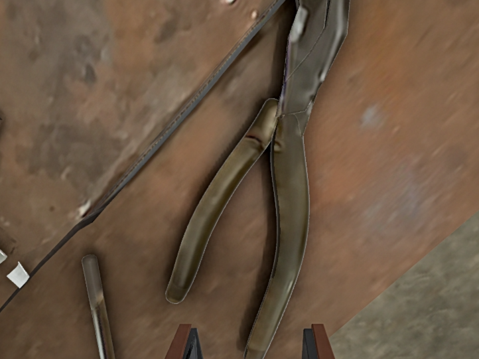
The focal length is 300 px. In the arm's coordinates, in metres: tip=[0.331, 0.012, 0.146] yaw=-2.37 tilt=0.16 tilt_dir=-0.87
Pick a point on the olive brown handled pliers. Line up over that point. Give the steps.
Olive brown handled pliers: pixel (290, 190)
Spot straight below the gripper: (255, 268)
Offset right in the image ≈ 0.018 m
Offset up in the image ≈ 0.052 m
Image right, in the arm's axes = (cos(yaw), sin(yaw)) = (cos(-2.37), sin(-2.37)) = (-0.717, -0.697)
Image up, in the arm's axes = (-sin(yaw), cos(yaw)) = (0.697, -0.717)
Move = offset right × image right + offset up × image up = 0.018 × (-0.717, -0.697) + 0.052 × (0.697, -0.717) = (0.023, -0.050) m
Target = tip + move = (0.331, 0.012) + (0.023, -0.050) = (0.354, -0.038) m
Distance to move = √(0.023² + (-0.050)²) = 0.055 m
Lined up before moving (within 0.02 m)? 0.055 ≥ 0.02, so no
